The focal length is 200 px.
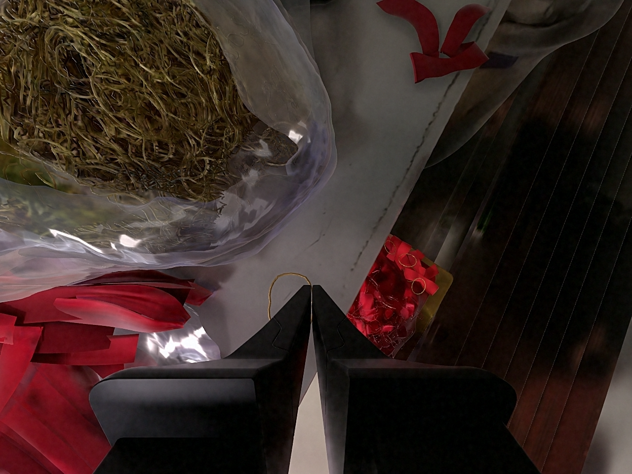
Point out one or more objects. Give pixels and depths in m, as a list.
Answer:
- red bow (459, 30): 0.152 m

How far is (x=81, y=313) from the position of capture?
11.1cm

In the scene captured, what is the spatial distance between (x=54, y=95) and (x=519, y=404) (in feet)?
2.32

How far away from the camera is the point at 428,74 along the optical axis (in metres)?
0.15

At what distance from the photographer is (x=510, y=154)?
1.426 feet

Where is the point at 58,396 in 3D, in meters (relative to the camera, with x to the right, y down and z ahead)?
(-0.153, 0.094, 0.119)

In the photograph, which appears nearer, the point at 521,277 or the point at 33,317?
the point at 33,317

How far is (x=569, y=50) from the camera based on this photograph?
0.45 metres

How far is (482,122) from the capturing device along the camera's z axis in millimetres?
531

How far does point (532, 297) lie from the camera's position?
39.6 cm

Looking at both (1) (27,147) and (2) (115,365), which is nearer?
(1) (27,147)

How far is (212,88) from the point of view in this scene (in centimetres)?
12.0

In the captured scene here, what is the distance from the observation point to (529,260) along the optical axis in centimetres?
40.7

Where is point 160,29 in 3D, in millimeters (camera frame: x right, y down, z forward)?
(-84, -111, 108)

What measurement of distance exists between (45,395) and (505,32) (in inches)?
24.61

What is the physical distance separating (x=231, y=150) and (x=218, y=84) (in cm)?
4.0

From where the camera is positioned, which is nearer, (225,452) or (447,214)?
(225,452)

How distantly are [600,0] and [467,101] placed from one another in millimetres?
175
